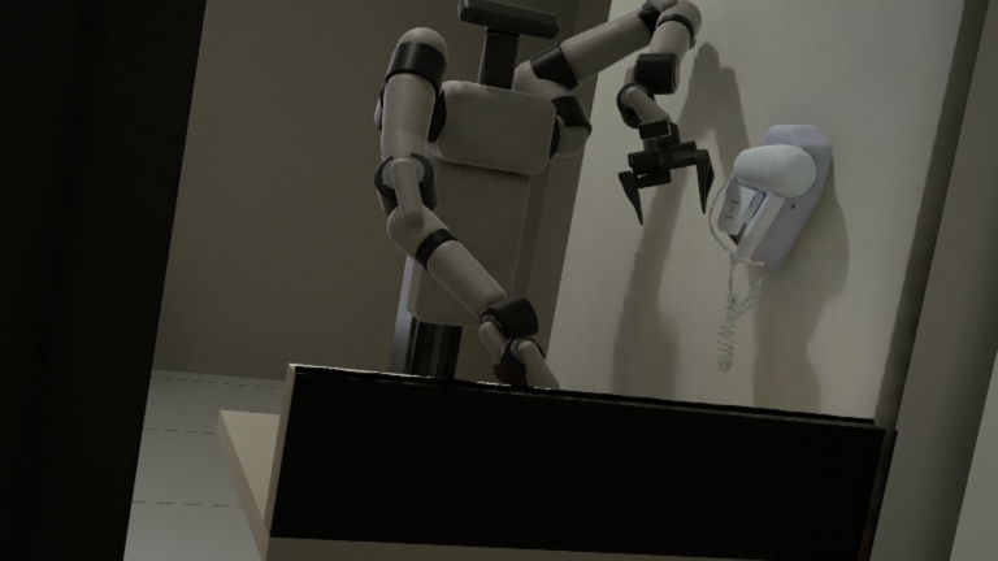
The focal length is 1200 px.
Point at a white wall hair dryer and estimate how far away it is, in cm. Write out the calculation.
Pixel: (763, 230)
Opposite edges: (735, 259), (805, 124)
Span in the image = sqrt((805 - 735)^2 + (259 - 124)^2) = 152 px
True span ≈ 22.1 cm
Distance = focal length * true span / span in the image = 1200 * 22.1 / 152 = 174.5 cm
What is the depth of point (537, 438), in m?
1.393
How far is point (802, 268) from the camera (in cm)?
177.0
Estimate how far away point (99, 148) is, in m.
1.144
